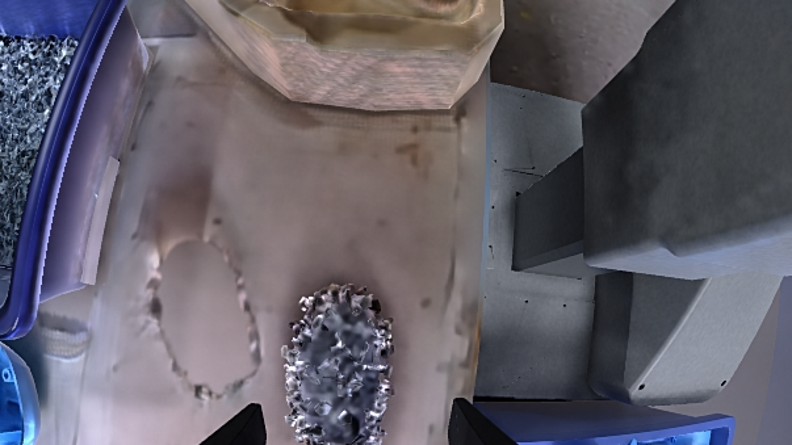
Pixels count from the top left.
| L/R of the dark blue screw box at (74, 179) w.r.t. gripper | Left. |
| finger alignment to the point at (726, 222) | 0.203 meters right, 0.034 meters up. |
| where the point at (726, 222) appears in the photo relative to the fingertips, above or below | Above. |
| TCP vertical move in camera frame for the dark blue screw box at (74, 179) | Up. |
